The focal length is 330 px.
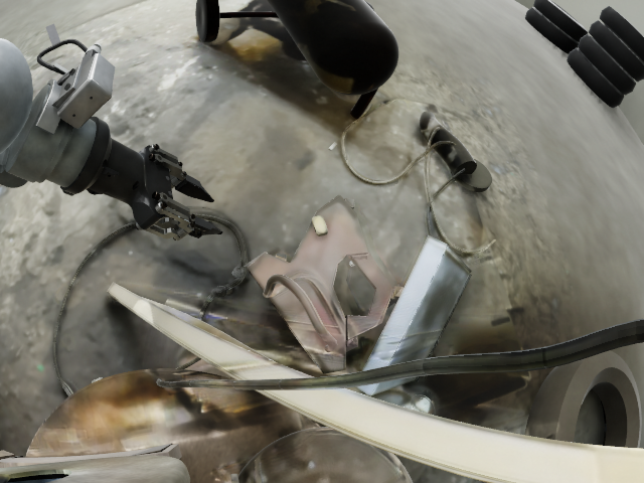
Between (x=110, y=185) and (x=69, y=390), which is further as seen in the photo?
(x=69, y=390)

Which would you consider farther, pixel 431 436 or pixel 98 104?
pixel 98 104

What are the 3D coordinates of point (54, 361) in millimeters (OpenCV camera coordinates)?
(-461, 207, 415)

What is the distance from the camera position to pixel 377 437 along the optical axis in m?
0.141

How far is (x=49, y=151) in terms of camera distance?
17.5cm

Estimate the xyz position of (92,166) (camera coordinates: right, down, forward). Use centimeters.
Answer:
(-18.0, -5.9, 21.2)

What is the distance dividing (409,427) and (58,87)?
312 mm

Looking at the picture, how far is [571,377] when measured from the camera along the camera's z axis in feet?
1.649

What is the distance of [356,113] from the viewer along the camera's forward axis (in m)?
0.717

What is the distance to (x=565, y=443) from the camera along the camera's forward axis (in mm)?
92

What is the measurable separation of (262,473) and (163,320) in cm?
18.9

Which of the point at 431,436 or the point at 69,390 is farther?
the point at 69,390

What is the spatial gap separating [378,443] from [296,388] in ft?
0.170

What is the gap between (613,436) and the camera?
50.7 centimetres

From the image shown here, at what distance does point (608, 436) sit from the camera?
522 mm

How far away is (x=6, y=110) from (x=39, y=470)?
23.2 cm

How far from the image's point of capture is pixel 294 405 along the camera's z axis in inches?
7.01
